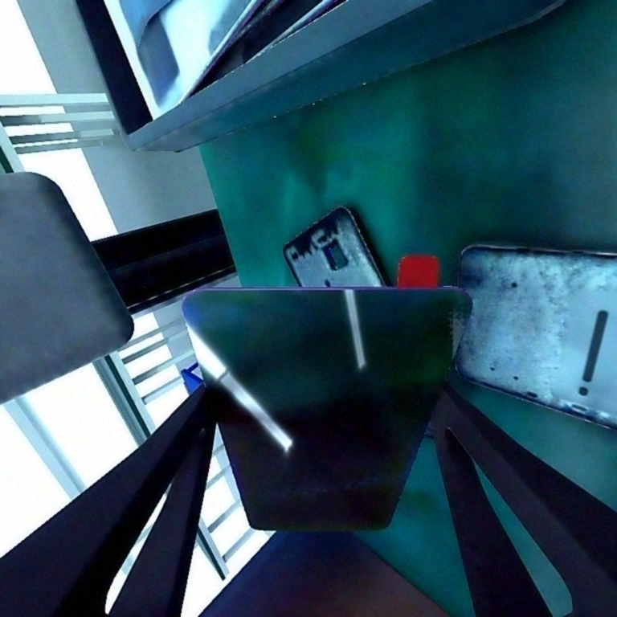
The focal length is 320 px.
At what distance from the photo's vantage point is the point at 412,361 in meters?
0.10

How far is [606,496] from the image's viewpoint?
15.8cm

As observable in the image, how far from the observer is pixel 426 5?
0.07m

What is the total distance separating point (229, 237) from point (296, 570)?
0.38 m

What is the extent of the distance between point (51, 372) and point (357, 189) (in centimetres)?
27.0

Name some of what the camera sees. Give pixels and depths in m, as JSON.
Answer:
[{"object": "phone screen panel", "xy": [328, 402], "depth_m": 0.108}]

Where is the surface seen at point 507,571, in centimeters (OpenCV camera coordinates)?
(5.2, 6.9, 8.5)

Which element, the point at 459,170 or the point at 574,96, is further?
the point at 459,170

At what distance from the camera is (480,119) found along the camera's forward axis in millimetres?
130

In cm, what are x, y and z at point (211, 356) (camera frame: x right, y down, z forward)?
(-2.8, 1.4, 9.5)

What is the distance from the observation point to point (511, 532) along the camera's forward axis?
21.0 centimetres

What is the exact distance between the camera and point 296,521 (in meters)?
0.17

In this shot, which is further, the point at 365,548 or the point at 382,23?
the point at 365,548

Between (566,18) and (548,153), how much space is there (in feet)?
0.13

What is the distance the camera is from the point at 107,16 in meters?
0.19

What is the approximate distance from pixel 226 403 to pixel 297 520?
102mm

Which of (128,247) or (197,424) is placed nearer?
(197,424)

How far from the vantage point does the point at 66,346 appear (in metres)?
0.26
